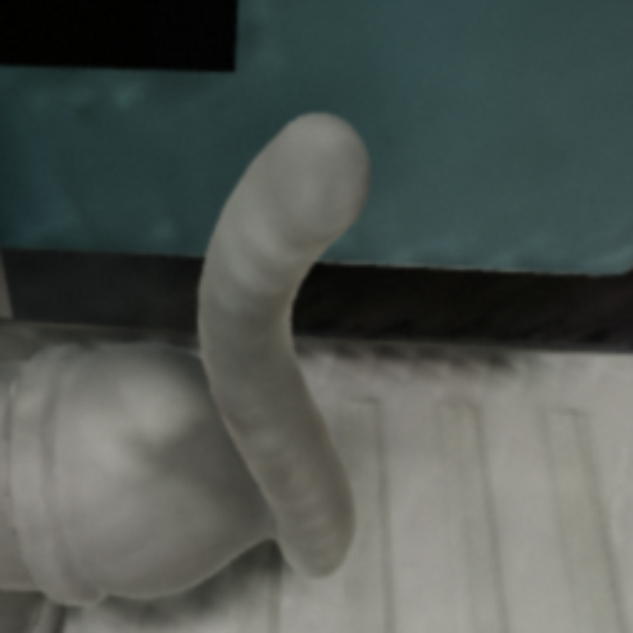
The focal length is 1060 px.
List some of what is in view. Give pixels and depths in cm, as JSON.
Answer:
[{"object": "tap", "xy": [139, 508], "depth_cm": 11.4}]

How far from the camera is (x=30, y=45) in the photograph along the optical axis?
117mm

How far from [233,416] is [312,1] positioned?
0.046 meters

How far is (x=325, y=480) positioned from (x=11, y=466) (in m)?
0.036

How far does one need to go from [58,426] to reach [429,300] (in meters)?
0.098

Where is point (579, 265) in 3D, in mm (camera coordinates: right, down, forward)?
(33, -6, 144)

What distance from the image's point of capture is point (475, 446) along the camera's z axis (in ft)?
0.626

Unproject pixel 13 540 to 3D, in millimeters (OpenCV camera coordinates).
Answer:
(-35, 26, 117)

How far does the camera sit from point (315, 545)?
0.366ft

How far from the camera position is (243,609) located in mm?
163

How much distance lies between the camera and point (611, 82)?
0.404 ft

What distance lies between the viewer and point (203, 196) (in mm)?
134

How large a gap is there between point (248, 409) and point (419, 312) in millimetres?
114

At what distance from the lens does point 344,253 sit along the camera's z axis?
0.466 feet

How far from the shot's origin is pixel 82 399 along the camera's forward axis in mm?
118
